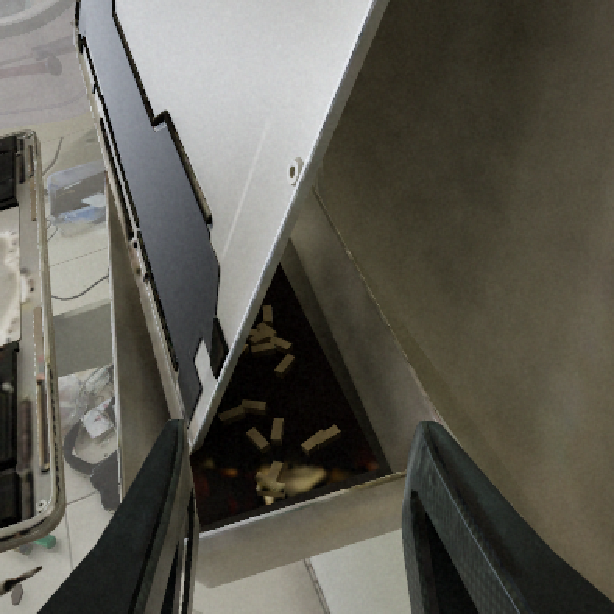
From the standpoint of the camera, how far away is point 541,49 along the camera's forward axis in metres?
0.124

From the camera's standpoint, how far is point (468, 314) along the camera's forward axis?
0.192 metres

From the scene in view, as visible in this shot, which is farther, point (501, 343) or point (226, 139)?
point (501, 343)

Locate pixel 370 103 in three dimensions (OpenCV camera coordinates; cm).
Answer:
(2.1, -6.8, 21.1)

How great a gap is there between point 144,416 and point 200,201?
0.071 metres

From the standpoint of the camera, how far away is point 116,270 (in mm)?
229

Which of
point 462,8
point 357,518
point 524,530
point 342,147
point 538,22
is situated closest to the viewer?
point 524,530

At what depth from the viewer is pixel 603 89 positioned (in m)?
0.113

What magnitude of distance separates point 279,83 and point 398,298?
0.133 metres

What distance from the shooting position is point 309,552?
7.06 inches

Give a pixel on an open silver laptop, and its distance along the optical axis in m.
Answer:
[2,457], 0.211 m

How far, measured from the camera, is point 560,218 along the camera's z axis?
5.34 inches

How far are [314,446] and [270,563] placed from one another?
0.036 metres

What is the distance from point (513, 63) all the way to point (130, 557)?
120 mm

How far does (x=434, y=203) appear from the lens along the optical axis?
0.190 metres

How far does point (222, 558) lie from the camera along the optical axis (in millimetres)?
160

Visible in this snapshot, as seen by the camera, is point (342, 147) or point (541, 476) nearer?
point (541, 476)

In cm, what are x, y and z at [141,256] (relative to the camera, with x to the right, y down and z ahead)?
(-6.6, -2.0, 23.7)
